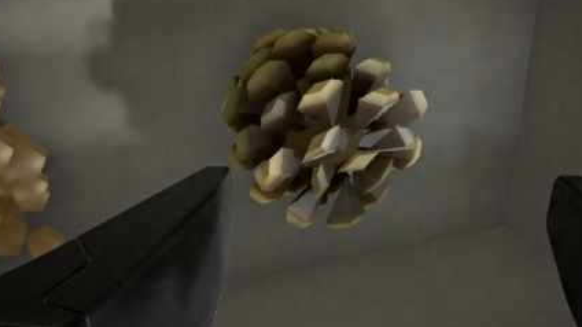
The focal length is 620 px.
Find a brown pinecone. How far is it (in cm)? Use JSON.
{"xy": [286, 98], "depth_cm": 13.4}
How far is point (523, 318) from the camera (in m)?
0.179
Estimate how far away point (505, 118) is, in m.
0.210
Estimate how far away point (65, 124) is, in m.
0.155
